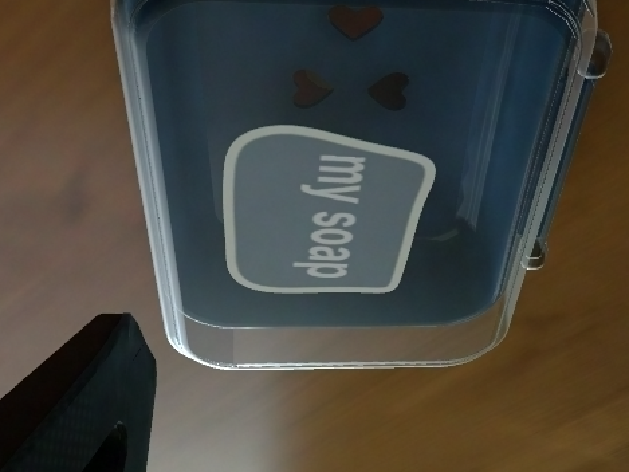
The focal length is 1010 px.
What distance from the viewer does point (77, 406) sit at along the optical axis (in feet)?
0.382

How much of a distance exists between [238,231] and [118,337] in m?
0.073

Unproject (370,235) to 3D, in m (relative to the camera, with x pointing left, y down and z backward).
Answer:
(-0.011, 0.000, -0.203)

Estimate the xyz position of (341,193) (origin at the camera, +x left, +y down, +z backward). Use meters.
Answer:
(-0.005, -0.008, -0.194)

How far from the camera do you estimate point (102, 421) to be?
124 mm

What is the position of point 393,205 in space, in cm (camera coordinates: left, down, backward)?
(-1.5, -0.6, -19.6)

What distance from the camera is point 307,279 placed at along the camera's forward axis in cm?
21.5

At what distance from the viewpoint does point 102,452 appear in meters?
0.132

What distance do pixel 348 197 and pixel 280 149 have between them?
0.018 metres

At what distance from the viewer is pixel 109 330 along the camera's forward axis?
0.434 ft

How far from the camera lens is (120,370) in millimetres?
130

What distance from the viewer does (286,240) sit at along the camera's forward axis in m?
0.204

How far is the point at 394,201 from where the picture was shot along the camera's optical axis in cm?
19.5

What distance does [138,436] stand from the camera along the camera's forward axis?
137 mm
